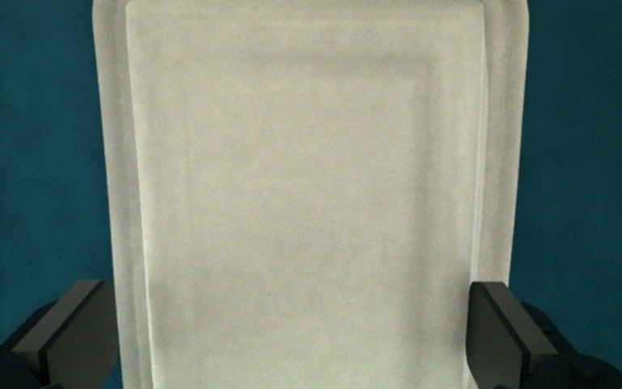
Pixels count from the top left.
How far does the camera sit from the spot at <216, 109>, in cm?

approx. 13.6cm

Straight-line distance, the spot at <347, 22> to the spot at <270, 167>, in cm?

approx. 3.6cm

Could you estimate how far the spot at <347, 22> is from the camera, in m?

approx. 0.130m

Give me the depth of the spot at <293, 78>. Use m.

approx. 0.134m

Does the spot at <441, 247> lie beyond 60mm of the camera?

yes

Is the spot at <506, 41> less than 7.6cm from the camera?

no

